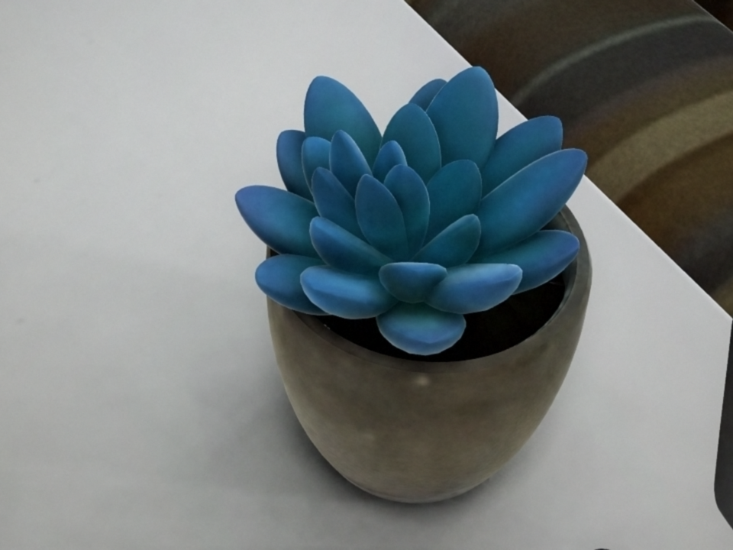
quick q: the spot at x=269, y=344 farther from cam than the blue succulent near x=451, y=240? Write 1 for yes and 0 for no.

1

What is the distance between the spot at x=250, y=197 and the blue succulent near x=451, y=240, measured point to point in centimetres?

3.6 cm.

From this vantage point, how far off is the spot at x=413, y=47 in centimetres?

33.8 cm.

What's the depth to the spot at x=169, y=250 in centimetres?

27.9 cm.

